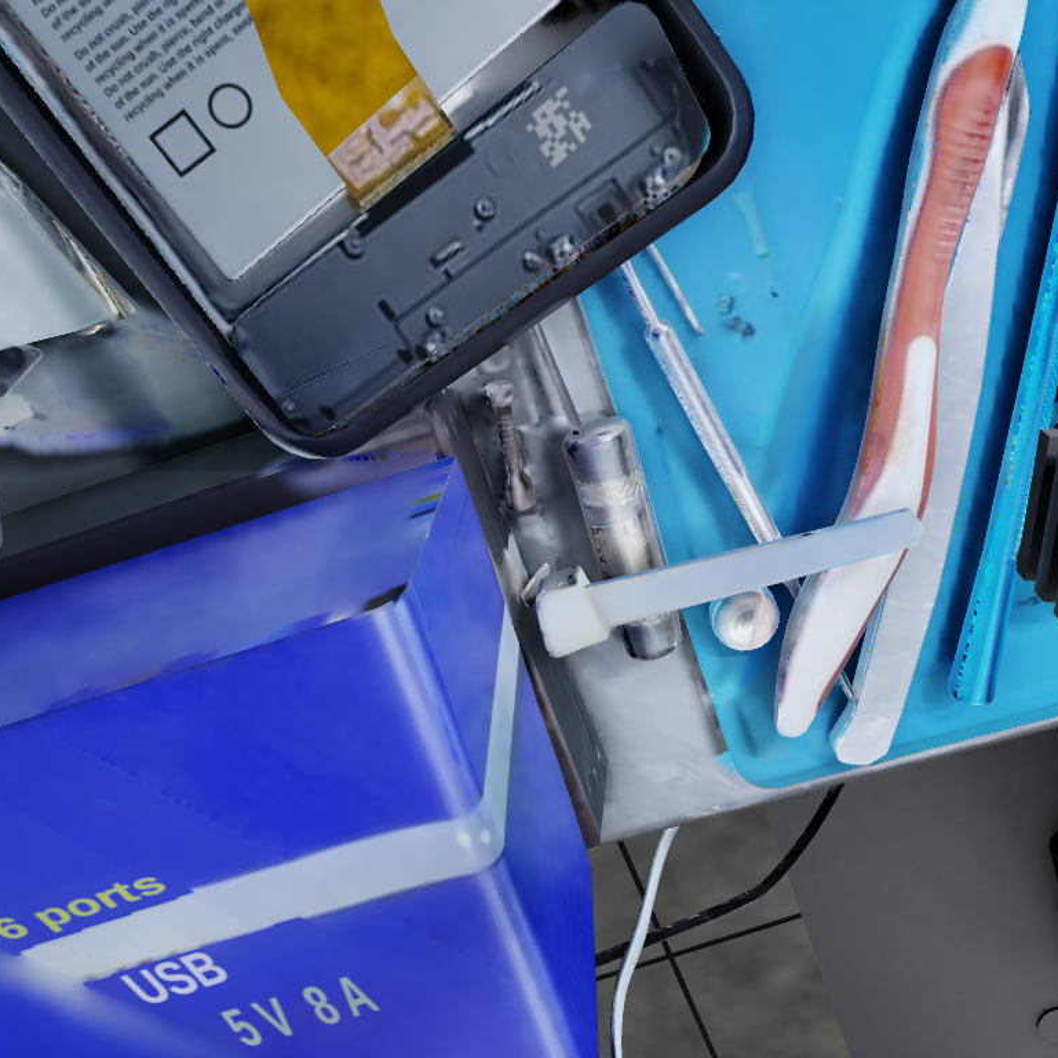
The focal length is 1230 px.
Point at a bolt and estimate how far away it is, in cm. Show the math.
Pixel: (514, 492)
Edges: (496, 380), (523, 511)
Apparent span = sqrt((523 - 496)**2 + (511 - 380)**2) = 134 px
True span ~ 2.3 cm
Distance from the camera = focal length * true span / apparent span = 1230 * 2.3 / 134 = 21.1 cm
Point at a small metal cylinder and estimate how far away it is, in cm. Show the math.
Pixel: (613, 473)
Edges: (565, 454), (633, 435)
Apparent span = sqrt((633 - 565)**2 + (454 - 435)**2) = 71 px
True span ~ 1.2 cm
Distance from the camera = focal length * true span / apparent span = 1230 * 1.2 / 71 = 20.8 cm
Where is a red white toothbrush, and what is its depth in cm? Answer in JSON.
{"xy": [922, 284], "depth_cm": 19.2}
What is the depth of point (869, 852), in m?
0.789
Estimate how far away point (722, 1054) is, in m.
1.272
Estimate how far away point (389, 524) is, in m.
0.165
